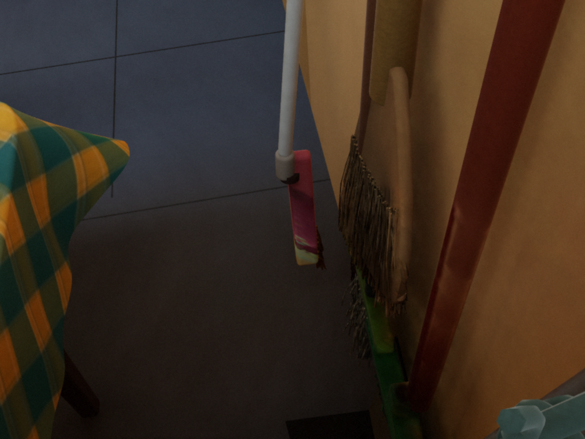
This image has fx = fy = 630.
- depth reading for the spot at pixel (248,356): 47.6 inches
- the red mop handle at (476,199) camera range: 16.5 inches
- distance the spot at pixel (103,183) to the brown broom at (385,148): 15.8 inches
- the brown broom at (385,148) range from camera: 23.5 inches
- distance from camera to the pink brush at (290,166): 34.1 inches
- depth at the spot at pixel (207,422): 44.6 inches
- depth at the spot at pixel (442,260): 19.4 inches
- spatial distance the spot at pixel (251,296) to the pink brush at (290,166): 19.3 inches
